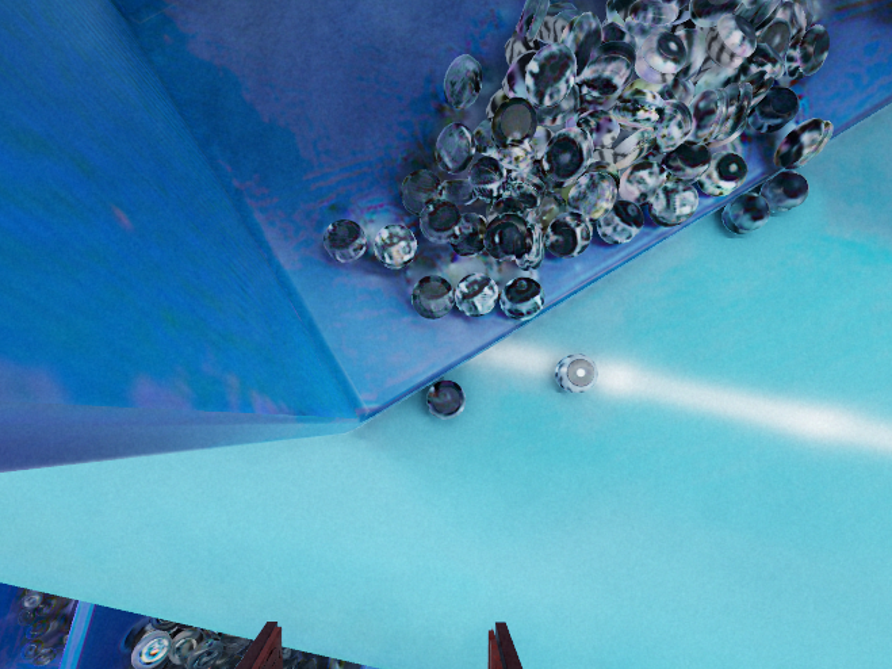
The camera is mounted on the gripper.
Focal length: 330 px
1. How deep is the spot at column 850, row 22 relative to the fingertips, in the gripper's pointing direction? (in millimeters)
92mm
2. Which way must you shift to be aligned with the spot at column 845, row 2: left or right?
right
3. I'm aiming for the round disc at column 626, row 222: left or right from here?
right
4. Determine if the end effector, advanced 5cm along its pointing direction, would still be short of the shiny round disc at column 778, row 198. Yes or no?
yes
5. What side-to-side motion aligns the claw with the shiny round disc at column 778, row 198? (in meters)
right: 0.221m
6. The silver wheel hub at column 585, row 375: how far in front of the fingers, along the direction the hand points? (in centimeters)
7.1cm
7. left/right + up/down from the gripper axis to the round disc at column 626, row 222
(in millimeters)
right: 120mm, up: 178mm
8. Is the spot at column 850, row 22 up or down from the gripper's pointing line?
up
